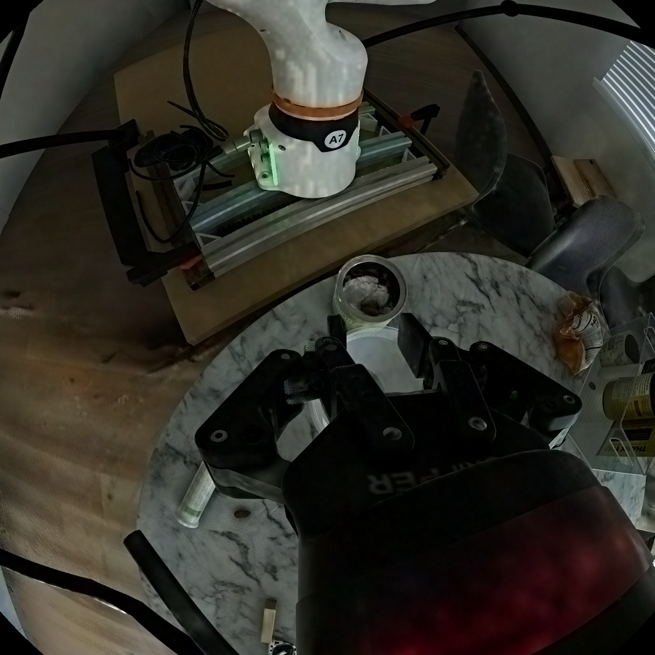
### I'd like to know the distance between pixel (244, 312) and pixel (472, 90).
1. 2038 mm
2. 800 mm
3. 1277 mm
2

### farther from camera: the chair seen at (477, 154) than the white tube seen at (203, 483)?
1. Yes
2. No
1

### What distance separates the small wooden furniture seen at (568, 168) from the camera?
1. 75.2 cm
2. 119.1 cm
2

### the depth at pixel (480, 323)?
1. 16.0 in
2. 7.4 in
1

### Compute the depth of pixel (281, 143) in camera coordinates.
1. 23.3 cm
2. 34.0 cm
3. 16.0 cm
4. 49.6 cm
2

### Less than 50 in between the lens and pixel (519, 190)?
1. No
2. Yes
2

